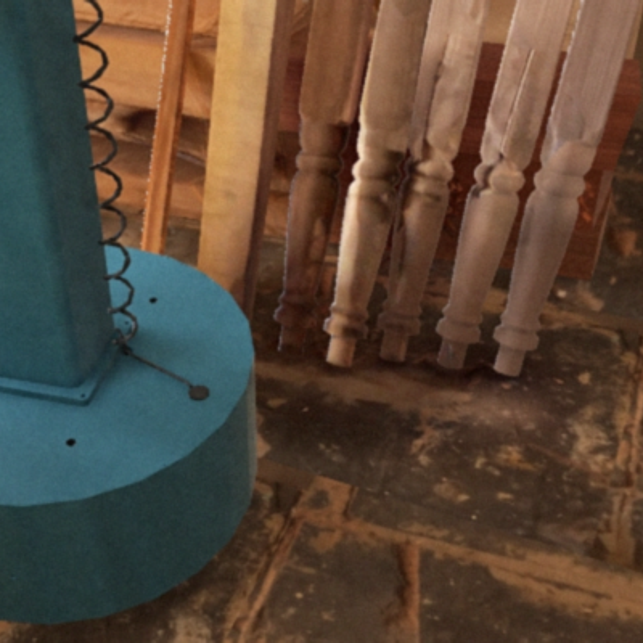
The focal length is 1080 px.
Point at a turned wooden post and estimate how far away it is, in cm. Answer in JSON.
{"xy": [391, 132], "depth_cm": 179.0}
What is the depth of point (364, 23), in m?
1.784
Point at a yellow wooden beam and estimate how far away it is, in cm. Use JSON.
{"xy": [254, 26], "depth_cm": 179.4}
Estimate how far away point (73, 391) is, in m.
1.420
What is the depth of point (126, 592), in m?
1.413
